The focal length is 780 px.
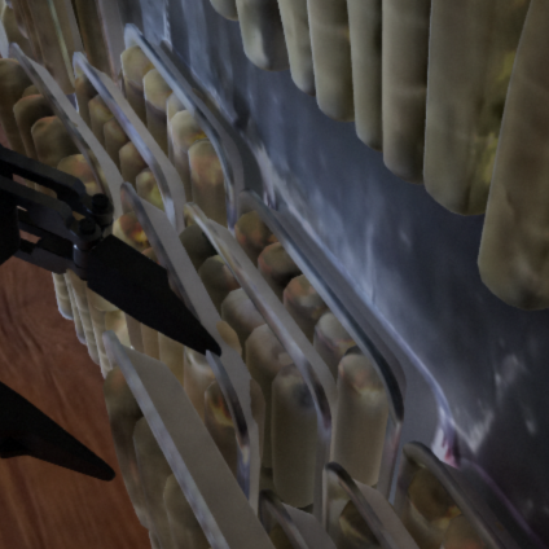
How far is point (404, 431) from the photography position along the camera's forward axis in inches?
13.27

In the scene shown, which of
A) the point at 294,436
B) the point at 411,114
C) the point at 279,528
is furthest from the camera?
the point at 294,436

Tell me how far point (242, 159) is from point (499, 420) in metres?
0.20

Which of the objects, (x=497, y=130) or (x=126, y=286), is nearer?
(x=497, y=130)

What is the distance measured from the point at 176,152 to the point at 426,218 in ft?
0.60

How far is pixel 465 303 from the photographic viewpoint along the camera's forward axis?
0.26m

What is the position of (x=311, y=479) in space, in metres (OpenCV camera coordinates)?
(0.016, 0.089, 0.332)

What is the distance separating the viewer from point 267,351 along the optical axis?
30.9 centimetres

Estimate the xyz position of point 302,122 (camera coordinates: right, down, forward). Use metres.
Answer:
(0.012, -0.062, 0.323)

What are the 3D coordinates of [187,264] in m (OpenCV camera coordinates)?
(-0.036, -0.004, 0.326)

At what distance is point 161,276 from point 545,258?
0.15 m

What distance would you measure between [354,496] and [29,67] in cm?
28.1

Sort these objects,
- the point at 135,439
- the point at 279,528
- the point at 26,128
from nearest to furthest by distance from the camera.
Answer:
the point at 135,439 → the point at 279,528 → the point at 26,128

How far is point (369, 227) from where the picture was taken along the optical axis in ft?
0.98

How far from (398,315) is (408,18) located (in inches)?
5.44

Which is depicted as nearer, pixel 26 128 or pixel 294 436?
pixel 294 436

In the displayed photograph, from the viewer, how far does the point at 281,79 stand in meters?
0.33

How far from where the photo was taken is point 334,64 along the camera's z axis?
237 mm

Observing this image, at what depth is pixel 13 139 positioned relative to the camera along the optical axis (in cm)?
45.5

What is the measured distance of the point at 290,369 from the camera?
0.30 meters

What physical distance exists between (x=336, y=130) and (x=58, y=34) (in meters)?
0.25

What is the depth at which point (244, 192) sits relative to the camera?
36.1 centimetres
